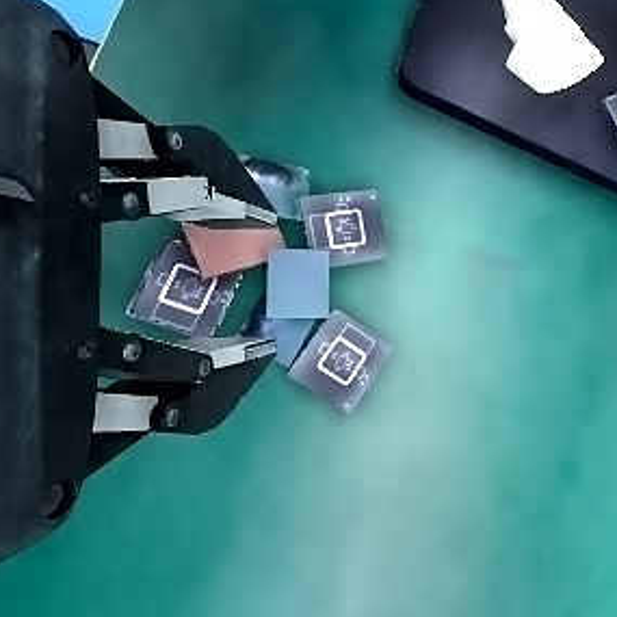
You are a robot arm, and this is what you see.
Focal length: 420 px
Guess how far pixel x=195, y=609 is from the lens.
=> around 21.1 centimeters
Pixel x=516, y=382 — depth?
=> around 21.5 centimeters
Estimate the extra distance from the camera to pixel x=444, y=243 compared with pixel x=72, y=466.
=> around 13.9 centimeters
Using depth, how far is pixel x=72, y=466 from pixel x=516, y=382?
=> around 20.6 centimeters
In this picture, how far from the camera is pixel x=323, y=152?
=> around 22.6 centimeters
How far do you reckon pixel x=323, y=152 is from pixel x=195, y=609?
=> around 21.7 centimeters
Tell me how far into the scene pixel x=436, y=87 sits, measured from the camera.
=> around 21.4 centimeters
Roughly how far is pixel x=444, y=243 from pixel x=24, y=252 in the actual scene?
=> around 19.1 centimeters
